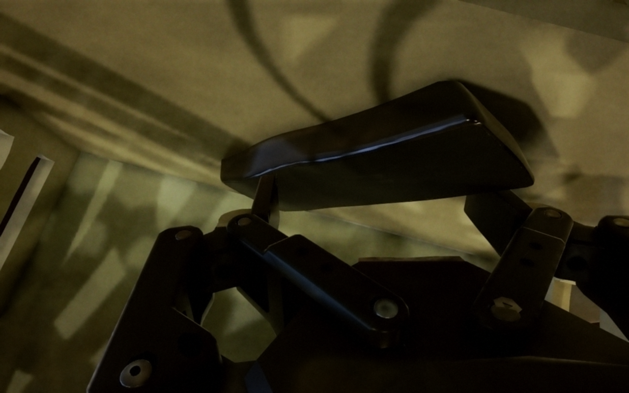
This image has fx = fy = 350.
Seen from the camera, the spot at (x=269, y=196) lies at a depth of 13.4 cm.
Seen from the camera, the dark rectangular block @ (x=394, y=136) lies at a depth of 11.3 cm.
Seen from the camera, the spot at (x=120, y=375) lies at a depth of 6.7 cm.
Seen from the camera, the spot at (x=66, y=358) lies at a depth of 25.7 cm.
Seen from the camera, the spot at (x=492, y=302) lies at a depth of 7.6 cm.
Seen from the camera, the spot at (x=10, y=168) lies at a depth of 24.0 cm.
